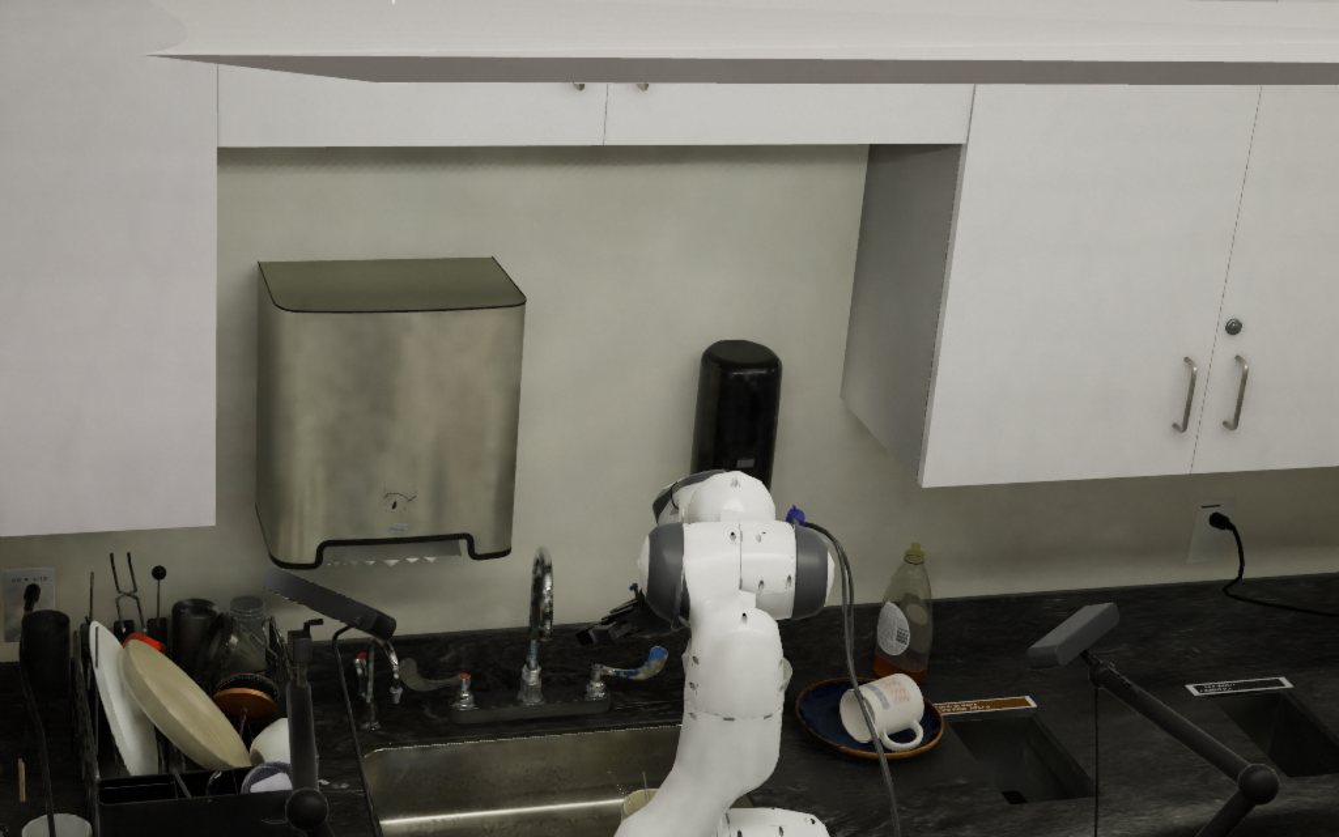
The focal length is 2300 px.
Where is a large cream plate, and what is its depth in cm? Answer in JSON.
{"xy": [169, 685], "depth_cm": 304.6}
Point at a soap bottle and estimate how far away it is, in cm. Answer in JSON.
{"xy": [897, 623], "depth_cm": 354.4}
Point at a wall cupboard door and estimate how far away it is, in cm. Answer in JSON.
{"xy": [1109, 221], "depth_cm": 307.9}
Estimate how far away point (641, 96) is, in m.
2.824
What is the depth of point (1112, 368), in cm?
317.3
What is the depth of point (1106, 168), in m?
3.045
